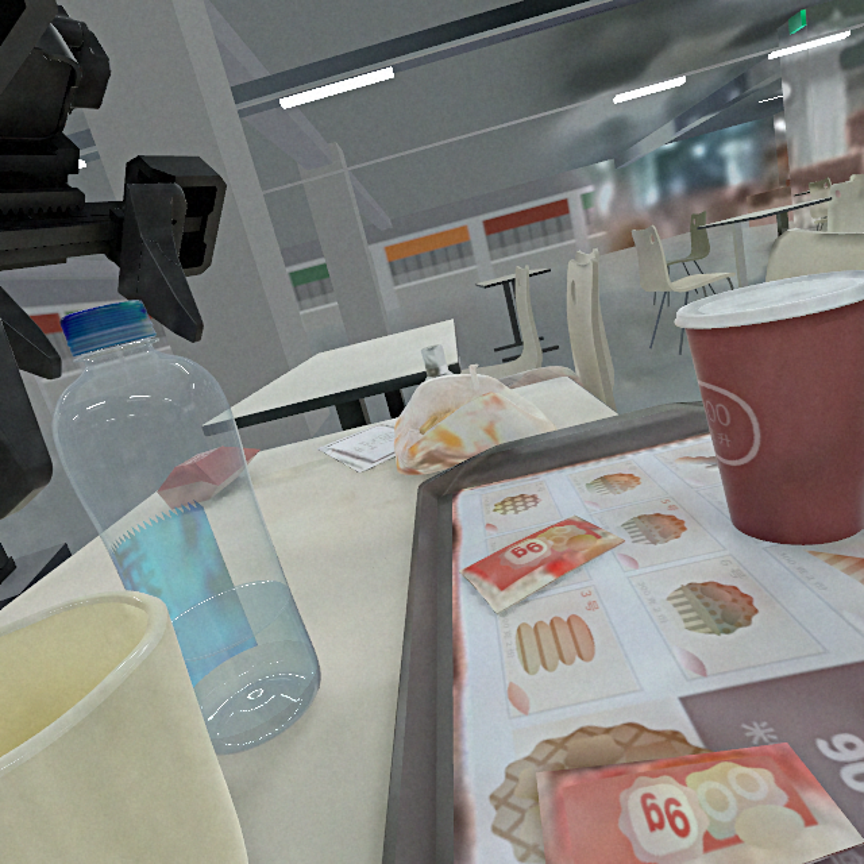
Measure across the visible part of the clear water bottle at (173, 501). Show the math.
Actual span ≈ 18.0 cm
Edge pixels: (107, 347), (275, 737)
Apparent span = sqrt((275 - 107)^2 + (737 - 347)^2) = 425 px
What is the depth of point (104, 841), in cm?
13.3
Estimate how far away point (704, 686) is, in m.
0.219
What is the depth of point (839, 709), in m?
0.195
